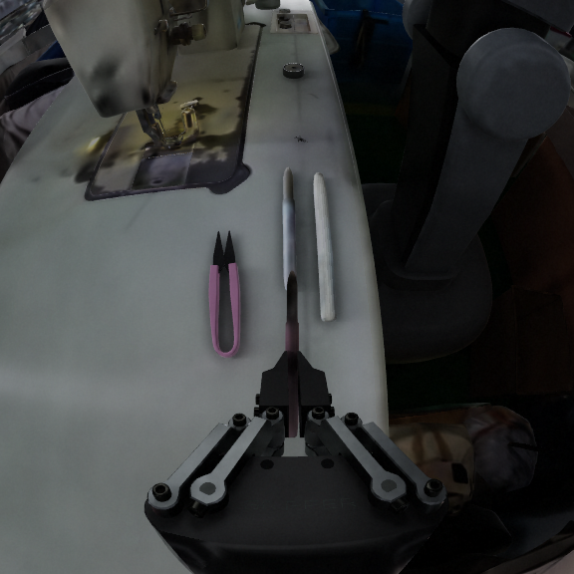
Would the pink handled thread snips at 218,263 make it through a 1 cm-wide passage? No
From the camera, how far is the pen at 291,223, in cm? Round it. Approx. 25 cm
